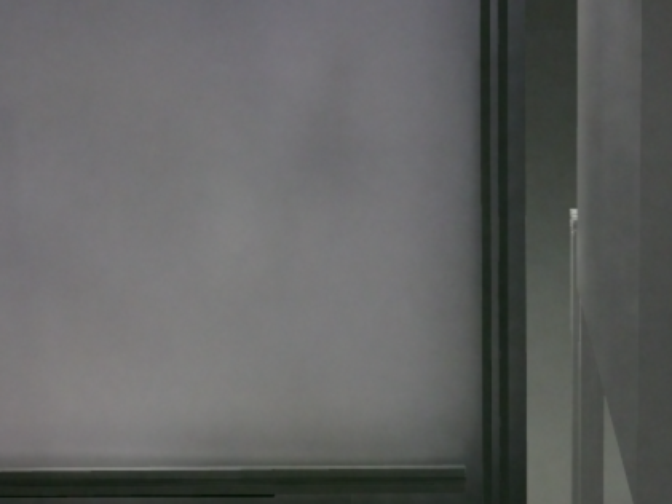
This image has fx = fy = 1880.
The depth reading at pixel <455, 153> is 6.7 feet.
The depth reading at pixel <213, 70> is 6.7 feet.
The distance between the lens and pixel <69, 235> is 6.9 feet.
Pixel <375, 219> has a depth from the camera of 6.8 feet.
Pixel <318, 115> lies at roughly 6.7 feet from the camera.
